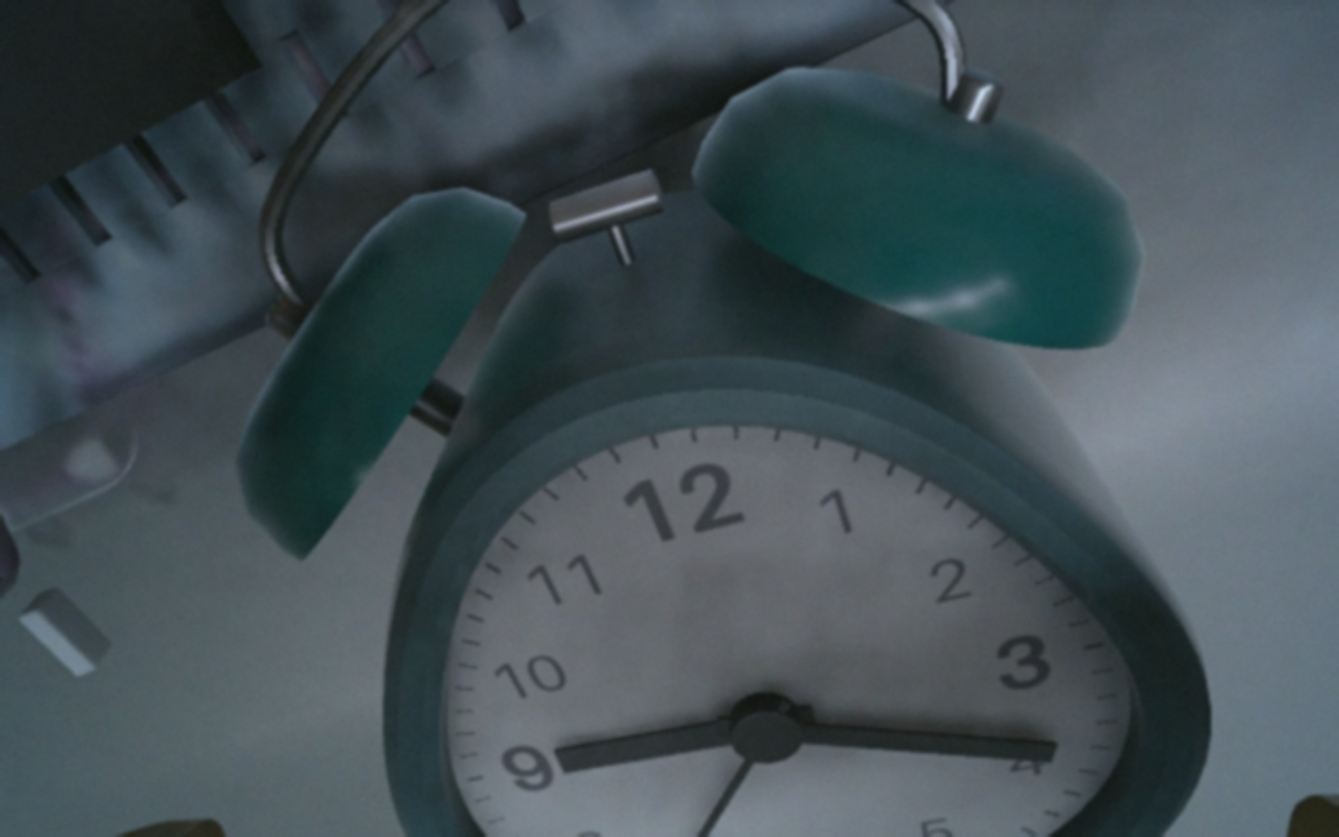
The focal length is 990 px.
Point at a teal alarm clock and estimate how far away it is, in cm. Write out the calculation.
Position in the image: (909, 597)
Edge pixels: (246, 418), (1066, 418)
Size in pixels = 1066 - 246 = 820 px
True size ~ 7.5 cm
Depth = focal length * true size / size in pixels = 990 * 7.5 / 820 = 9.1 cm
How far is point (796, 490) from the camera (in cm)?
8.7
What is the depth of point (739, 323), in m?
0.08
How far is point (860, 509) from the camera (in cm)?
8.8
